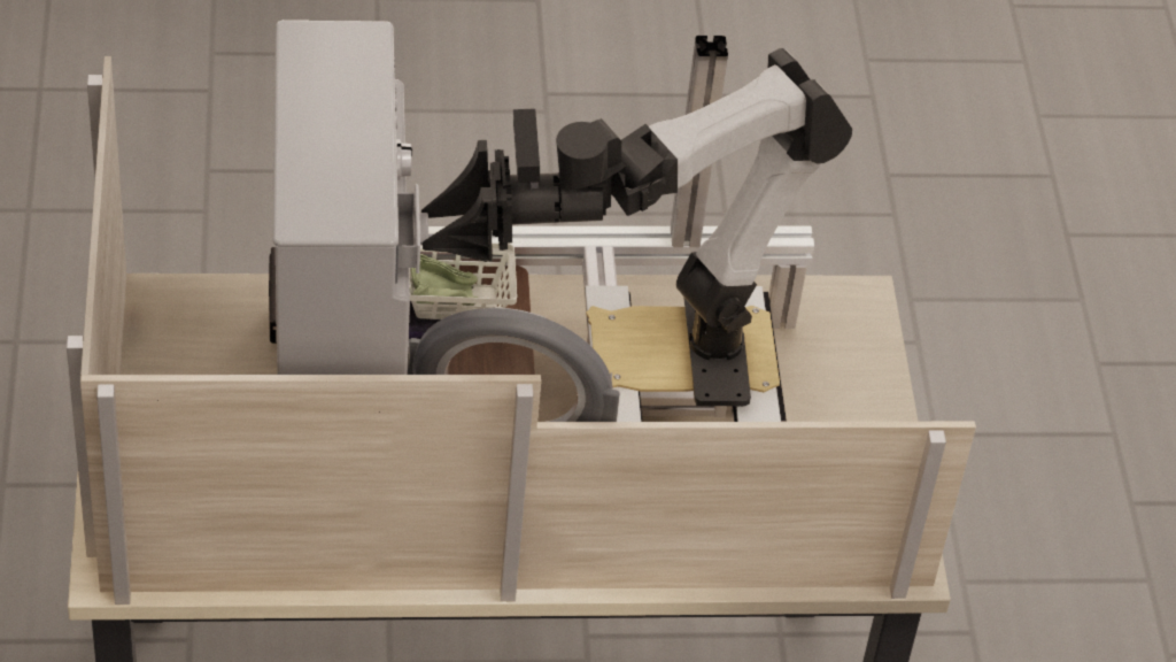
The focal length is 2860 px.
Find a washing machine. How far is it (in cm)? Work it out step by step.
Position in the image: (315, 148)
Opposite edges: (273, 197), (397, 197)
Span in the image = 397 - 273 = 124 px
Actual span ≈ 13.8 cm
Distance = focal length · actual span / span in the image = 2860 · 13.8 / 124 = 318.3 cm
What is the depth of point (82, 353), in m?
3.297
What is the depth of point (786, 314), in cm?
391.7
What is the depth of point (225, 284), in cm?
390.7
